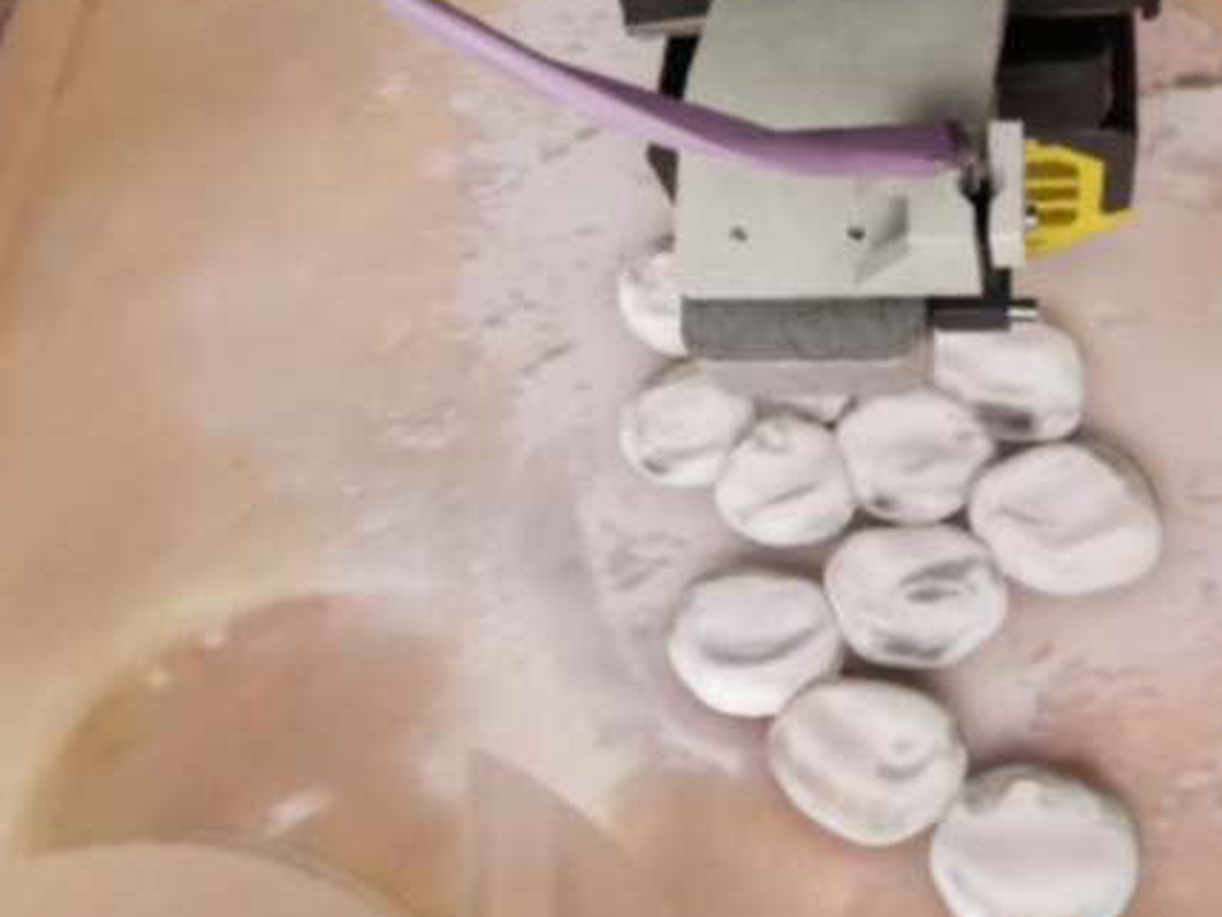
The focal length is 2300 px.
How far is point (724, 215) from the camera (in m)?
0.40
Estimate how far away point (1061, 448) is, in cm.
44.4
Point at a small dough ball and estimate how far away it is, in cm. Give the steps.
Position in the image: (1061, 832)
Edges: (937, 823), (1127, 899)
Apparent size = √((1127 - 937)² + (899 - 823)²) = 205 px
Physical size ≈ 3.3 cm
Distance = focal length · physical size / apparent size = 2300 · 3.3 / 205 = 37.0 cm
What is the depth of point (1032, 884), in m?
0.38
